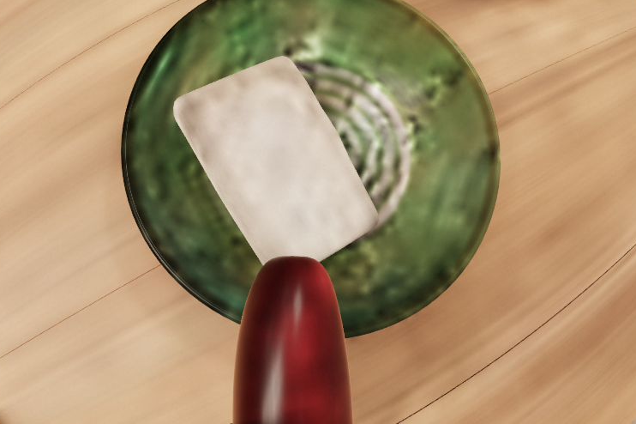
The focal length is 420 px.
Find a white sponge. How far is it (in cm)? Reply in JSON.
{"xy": [295, 201], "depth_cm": 20.3}
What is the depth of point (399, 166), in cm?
24.1
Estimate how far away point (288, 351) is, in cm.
11.8
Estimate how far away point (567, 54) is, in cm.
26.1
